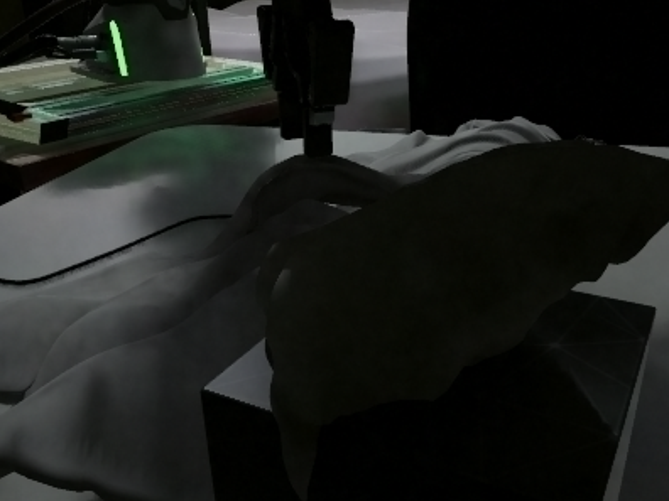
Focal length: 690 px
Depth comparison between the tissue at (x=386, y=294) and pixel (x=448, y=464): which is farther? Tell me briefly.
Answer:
The more distant is pixel (x=448, y=464).
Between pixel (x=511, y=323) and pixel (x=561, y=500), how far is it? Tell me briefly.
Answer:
The distance is about 1.6 inches.
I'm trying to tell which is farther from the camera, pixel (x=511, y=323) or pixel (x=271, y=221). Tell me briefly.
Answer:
It would be pixel (x=271, y=221).
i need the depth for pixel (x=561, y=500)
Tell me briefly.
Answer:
About 6.0 inches from the camera.
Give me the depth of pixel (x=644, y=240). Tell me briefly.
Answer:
It's 5.3 inches away.
